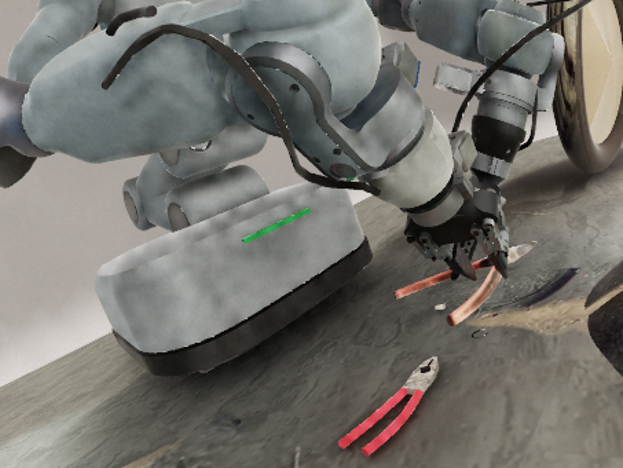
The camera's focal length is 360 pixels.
Input: Let me check the distance from the pliers at pixel (480,296) to the spot at pixel (242,98). I need it in cm. Use a full sentence.
Output: The actual distance between the pliers at pixel (480,296) and the spot at pixel (242,98) is close to 29.5 centimeters.
Input: Let me check the distance from the spot at pixel (424,415) to the spot at pixel (433,383). I need it in cm. Use a full sentence.
Output: The actual distance between the spot at pixel (424,415) and the spot at pixel (433,383) is close to 5.5 centimeters.
Input: Let me check the distance from the spot at pixel (484,154) to the spot at pixel (160,432). I need it in cm. Use a full sentence.
Output: The actual distance between the spot at pixel (484,154) and the spot at pixel (160,432) is close to 58.8 centimeters.
Input: Let me check the distance from the spot at pixel (350,300) to the spot at pixel (139,379). I need it in cm. Use a full sentence.
Output: The actual distance between the spot at pixel (350,300) and the spot at pixel (139,379) is close to 50.0 centimeters.
Input: How far away from the viewer does the pliers at pixel (480,296) sit (cm)? Use a full sentence.
Output: Looking through the camera, the pliers at pixel (480,296) are about 34.0 centimeters away.
Input: Find which of the spot at pixel (350,300) and the spot at pixel (433,383) lies farther from the camera. Use a full sentence.
Output: Of the spot at pixel (350,300) and the spot at pixel (433,383), the more distant from the viewpoint is the spot at pixel (350,300).
